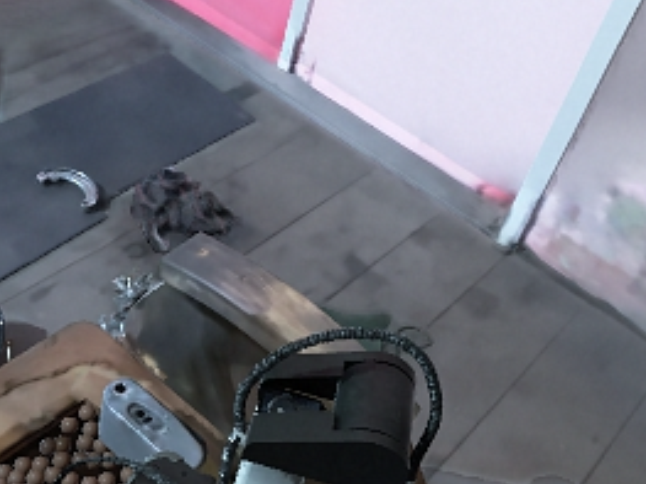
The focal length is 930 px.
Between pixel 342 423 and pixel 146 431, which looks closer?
pixel 342 423

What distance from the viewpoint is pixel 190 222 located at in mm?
1999

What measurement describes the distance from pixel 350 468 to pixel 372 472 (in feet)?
0.06

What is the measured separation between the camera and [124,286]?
1811 mm

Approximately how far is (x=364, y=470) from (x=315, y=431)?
4.7cm

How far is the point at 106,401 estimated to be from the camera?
104.6 centimetres

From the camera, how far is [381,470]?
0.69m

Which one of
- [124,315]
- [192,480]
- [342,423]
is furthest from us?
[124,315]

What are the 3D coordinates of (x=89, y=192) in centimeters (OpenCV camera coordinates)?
(-51.2, -10.7, 200.6)

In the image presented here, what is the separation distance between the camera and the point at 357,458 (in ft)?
2.26

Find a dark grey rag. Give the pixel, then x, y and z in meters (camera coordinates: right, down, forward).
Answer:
(168, 202), at (-0.338, -0.085, 2.006)

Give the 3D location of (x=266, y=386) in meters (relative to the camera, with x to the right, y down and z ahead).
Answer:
(-0.046, 0.118, 0.758)

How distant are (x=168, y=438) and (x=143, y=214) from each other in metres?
1.01

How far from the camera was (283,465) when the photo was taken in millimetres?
708

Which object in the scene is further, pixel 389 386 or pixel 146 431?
pixel 146 431

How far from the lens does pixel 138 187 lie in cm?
204.8

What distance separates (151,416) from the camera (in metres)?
1.05

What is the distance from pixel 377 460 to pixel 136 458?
0.45 meters
